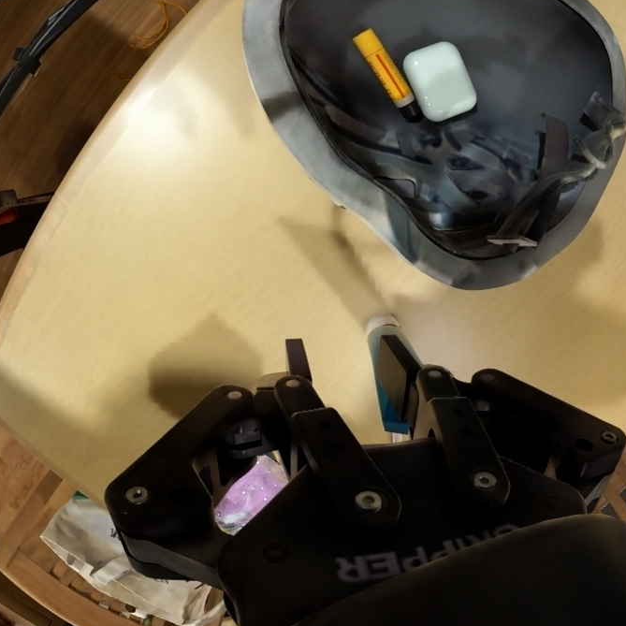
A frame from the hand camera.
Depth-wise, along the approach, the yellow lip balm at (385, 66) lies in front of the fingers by 9.8 centimeters.
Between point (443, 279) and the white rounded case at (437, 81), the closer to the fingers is point (443, 279).
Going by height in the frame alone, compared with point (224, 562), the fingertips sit higher.
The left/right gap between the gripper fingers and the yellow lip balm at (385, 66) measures 4.7 centimeters right.
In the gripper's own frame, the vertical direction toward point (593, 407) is down.
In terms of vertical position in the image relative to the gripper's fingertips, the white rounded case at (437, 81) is further up.
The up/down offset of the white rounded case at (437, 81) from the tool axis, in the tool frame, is 14.8 centimeters up.
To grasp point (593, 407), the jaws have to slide right.
